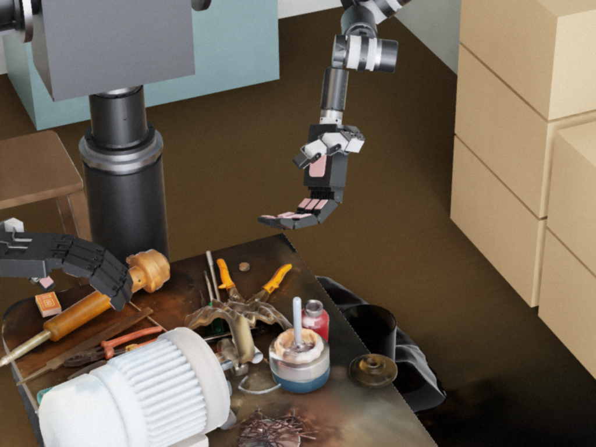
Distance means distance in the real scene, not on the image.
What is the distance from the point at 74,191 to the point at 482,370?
3.925 ft

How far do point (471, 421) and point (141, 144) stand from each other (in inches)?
50.97

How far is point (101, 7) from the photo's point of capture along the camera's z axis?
287.0 centimetres

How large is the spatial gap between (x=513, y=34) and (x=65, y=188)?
49.47 inches

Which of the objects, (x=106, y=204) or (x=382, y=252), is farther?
(x=382, y=252)

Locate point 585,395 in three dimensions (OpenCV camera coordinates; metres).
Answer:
(0.762, 0.456, 3.956)

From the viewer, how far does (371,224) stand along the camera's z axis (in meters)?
4.633

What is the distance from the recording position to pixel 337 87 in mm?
3109

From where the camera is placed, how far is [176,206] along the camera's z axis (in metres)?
4.733

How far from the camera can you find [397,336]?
4138mm

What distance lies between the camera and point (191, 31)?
9.746 ft

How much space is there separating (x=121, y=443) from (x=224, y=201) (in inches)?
87.91

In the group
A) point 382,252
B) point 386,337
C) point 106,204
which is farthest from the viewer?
point 382,252

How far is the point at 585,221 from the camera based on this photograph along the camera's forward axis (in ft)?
12.676

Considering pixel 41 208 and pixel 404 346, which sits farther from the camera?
pixel 41 208

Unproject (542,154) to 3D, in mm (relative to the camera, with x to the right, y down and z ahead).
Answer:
(655, -185, 3995)

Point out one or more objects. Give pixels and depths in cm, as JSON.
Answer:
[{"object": "orange handled cutters", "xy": [263, 298], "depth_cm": 307.4}, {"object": "round bronze disc", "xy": [381, 371], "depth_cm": 286.9}, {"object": "round container", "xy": [301, 372], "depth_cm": 280.7}, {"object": "flat metal file", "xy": [90, 344], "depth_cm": 296.5}, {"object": "red handled pliers", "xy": [108, 346], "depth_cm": 295.1}]

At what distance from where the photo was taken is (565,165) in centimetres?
389.2
